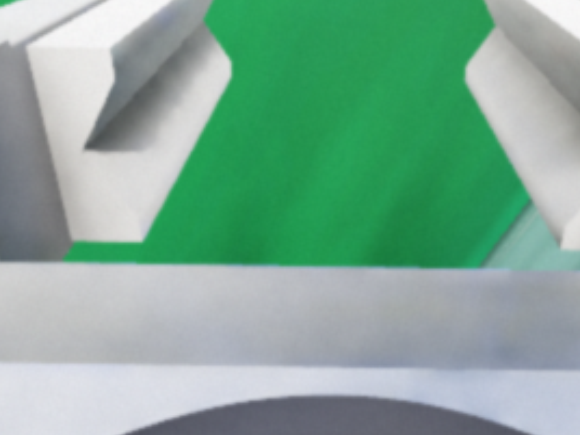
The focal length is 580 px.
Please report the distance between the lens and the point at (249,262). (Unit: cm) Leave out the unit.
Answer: 25.5
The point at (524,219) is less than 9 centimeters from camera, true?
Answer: no
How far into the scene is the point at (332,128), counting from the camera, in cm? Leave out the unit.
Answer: 21.9
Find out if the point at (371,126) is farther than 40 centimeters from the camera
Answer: no
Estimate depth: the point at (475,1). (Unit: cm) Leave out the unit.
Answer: 18.9
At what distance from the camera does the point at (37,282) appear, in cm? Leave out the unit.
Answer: 2.2
